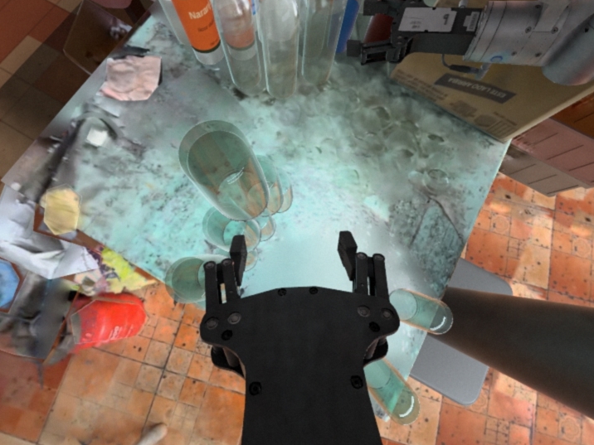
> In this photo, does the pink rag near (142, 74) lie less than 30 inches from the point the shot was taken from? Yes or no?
yes
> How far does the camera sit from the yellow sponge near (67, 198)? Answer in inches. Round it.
18 inches
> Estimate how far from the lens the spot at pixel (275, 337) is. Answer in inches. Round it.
4 inches
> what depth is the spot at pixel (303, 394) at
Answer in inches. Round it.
3 inches
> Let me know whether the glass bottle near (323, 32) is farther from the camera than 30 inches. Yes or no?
no
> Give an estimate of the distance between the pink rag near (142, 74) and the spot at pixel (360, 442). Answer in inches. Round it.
29 inches
